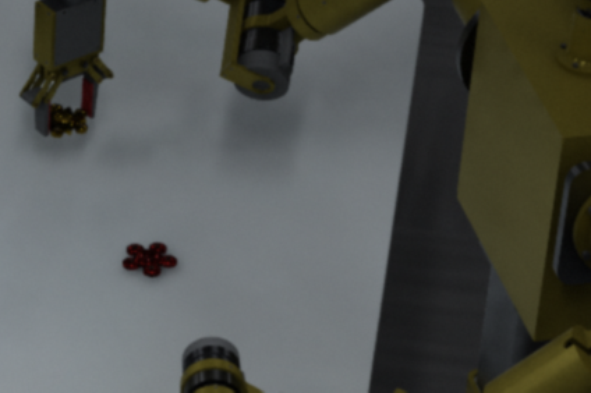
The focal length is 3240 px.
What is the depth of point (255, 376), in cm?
418.8
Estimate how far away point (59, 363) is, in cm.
418.3
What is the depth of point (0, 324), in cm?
424.2
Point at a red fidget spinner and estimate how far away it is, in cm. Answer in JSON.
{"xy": [149, 257], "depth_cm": 436.8}
